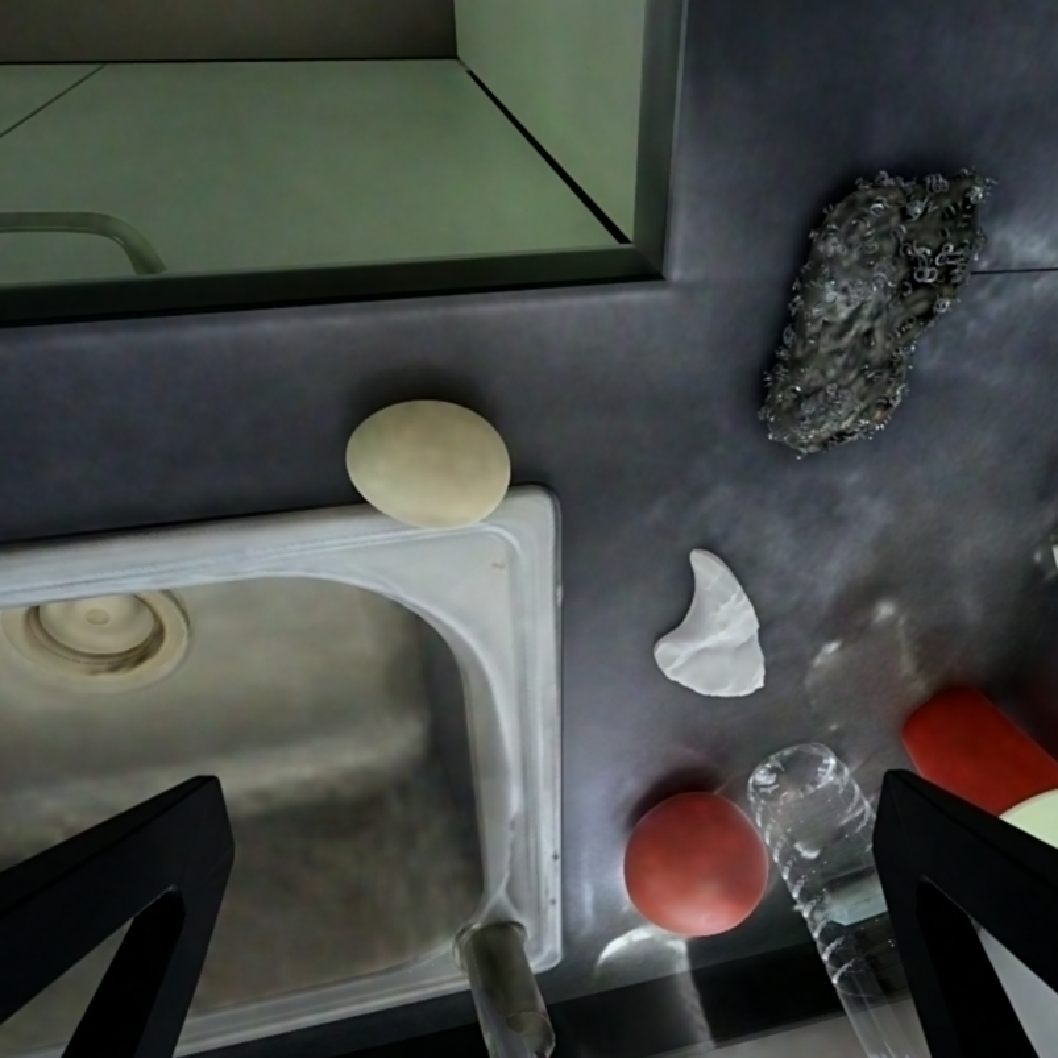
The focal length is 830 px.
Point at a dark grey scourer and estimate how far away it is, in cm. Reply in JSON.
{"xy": [918, 248], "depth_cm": 27.5}
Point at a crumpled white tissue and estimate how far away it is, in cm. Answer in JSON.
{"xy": [726, 659], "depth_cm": 39.1}
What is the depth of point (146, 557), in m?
0.30
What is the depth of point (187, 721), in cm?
56.5
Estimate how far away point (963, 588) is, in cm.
42.8
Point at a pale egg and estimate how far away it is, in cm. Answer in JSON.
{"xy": [445, 448], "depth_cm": 26.5}
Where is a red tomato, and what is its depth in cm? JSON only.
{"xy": [687, 890], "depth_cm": 43.0}
